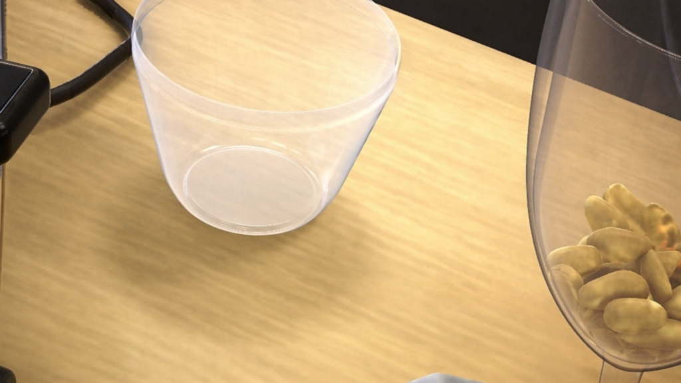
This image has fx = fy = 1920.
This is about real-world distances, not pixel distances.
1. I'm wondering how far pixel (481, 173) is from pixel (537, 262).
Around 5.3 centimeters, point to point.
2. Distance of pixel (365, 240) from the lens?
Its depth is about 68.6 centimeters.
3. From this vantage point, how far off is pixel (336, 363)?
63.4 centimeters.
